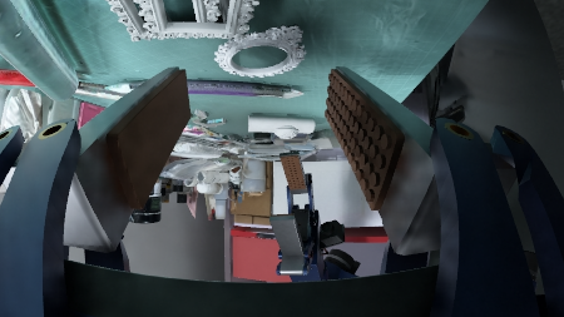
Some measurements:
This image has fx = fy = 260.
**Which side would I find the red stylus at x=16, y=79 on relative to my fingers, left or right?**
left

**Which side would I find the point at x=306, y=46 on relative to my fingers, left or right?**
right

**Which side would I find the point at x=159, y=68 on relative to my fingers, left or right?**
left

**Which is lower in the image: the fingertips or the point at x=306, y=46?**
the fingertips

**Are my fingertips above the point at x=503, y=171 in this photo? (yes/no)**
yes

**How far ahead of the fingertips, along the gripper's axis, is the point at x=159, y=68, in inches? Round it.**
2 inches

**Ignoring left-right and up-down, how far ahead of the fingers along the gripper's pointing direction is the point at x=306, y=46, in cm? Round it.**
3 centimetres

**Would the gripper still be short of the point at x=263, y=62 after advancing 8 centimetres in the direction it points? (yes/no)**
no

